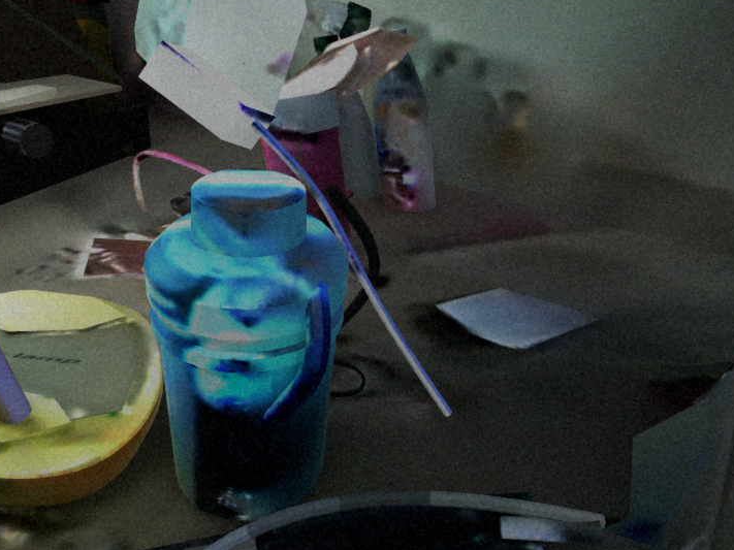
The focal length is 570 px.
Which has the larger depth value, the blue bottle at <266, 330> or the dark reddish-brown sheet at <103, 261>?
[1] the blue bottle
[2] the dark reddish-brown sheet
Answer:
[2]
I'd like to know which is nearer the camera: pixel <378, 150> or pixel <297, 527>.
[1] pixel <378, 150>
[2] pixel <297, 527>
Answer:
[2]
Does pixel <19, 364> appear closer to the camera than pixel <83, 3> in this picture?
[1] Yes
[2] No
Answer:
[1]
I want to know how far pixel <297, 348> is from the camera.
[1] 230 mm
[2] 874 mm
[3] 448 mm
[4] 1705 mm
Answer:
[1]
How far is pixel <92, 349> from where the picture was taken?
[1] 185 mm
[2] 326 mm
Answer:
[2]
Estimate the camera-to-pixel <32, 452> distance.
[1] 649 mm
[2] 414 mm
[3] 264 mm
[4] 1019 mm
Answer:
[3]
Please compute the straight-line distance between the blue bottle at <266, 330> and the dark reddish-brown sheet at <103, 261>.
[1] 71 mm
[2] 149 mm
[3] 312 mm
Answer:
[3]
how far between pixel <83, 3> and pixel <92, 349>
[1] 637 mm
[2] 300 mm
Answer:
[1]
